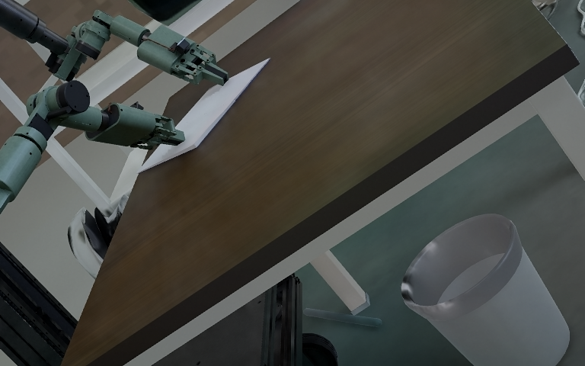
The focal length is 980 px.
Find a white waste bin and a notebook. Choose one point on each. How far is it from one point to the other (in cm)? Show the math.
White waste bin: at (478, 280), depth ≈ 208.3 cm
Notebook: at (197, 119), depth ≈ 205.4 cm
Offset in the image plane ≈ 68.1 cm
Depth offset = 208.3 − 205.4 = 2.9 cm
Straight-line distance = √(offset in the image plane² + depth offset²) = √(68.1² + 2.9²) = 68.2 cm
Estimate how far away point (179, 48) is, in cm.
214.2
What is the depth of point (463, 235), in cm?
204.8
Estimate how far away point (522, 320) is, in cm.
187.8
